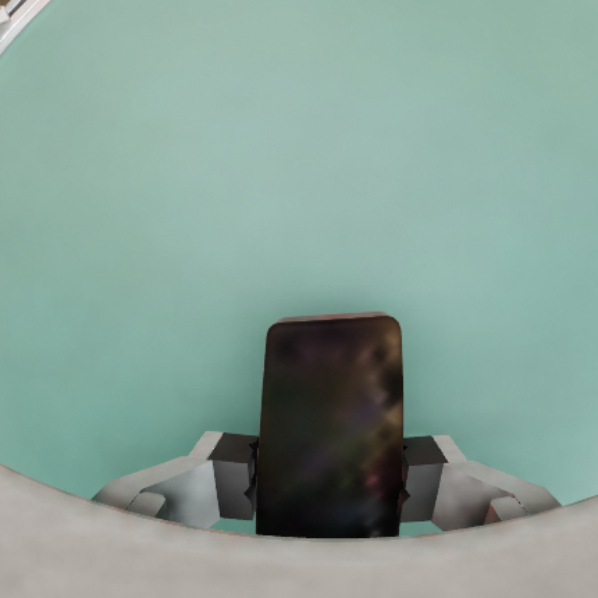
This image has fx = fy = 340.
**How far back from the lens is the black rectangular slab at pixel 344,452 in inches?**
roughly 2.9 inches

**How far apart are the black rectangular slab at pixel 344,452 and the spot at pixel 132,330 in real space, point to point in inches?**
roughly 3.4 inches

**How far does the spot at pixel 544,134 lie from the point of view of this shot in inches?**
roughly 3.9 inches

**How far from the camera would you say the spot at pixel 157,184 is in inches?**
roughly 4.4 inches

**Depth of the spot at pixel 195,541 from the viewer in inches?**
roughly 1.4 inches

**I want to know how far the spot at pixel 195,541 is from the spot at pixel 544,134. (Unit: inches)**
roughly 6.3 inches

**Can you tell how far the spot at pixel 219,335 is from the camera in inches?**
roughly 4.5 inches

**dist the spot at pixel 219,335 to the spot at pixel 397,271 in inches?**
roughly 2.5 inches

